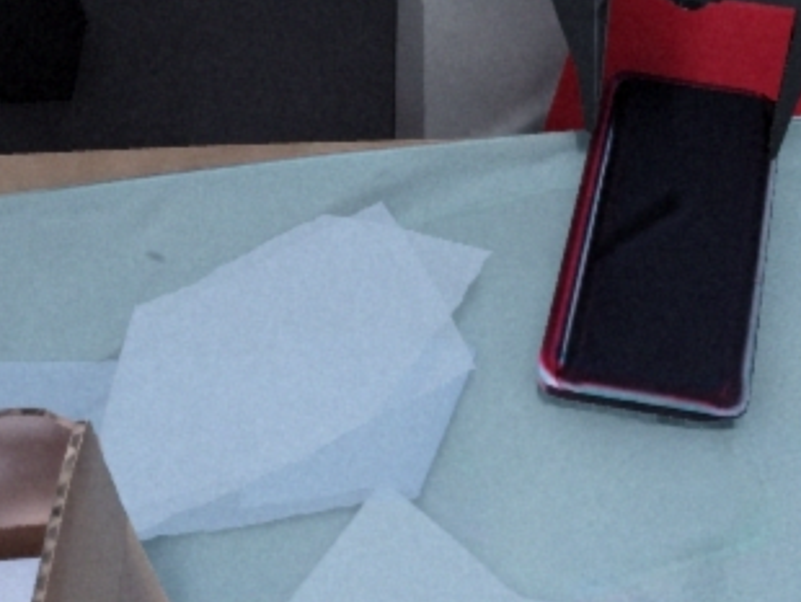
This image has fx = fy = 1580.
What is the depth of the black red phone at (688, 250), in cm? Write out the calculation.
Actual span ≈ 8.5 cm
Opposite edges: (568, 230), (767, 263)
Apparent span = √((767 - 568)² + (263 - 230)²) = 202 px
Depth = focal length · actual span / apparent span = 1580 · 8.5 / 202 = 66.5 cm
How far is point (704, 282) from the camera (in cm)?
65.9
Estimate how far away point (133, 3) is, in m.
1.198
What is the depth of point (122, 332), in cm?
66.3
